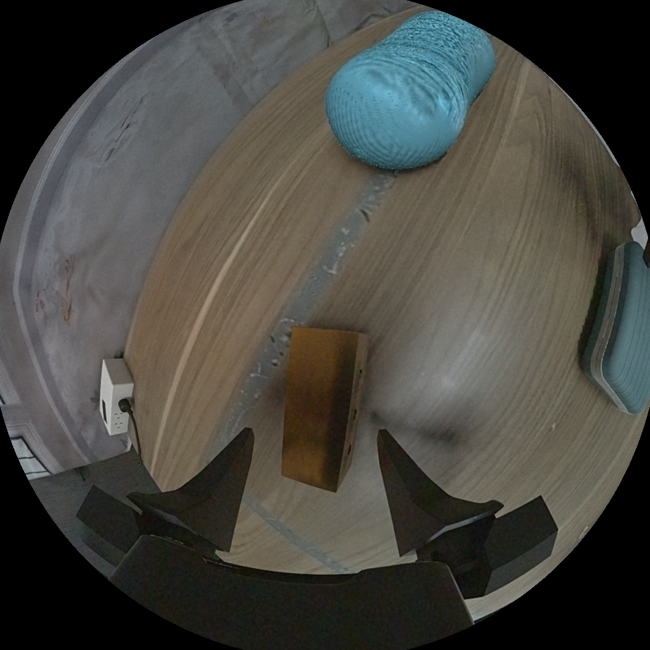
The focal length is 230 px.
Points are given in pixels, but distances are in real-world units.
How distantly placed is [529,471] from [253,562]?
351mm

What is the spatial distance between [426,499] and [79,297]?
17.15 inches

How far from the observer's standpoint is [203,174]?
0.250 meters

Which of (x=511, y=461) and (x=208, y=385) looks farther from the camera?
(x=208, y=385)

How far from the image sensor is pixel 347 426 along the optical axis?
0.122 m

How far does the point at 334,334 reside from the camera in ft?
0.414

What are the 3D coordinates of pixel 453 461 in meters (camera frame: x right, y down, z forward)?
(0.094, 0.099, 0.130)

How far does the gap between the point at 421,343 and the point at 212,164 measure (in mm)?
343

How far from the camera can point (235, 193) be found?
0.219 metres

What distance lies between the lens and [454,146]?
138mm

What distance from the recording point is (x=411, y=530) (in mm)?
66

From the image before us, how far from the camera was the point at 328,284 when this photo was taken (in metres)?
0.172

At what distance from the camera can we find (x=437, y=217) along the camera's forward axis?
0.145m

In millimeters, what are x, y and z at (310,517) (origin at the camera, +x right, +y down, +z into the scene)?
(-14, 182, 166)

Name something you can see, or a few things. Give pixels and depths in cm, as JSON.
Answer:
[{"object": "orange brown block", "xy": [329, 362], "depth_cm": 12.6}, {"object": "white power outlet box", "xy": [117, 376], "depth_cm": 26.5}]

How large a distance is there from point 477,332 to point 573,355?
92mm

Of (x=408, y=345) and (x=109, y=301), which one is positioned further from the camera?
(x=109, y=301)

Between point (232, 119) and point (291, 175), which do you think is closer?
point (291, 175)
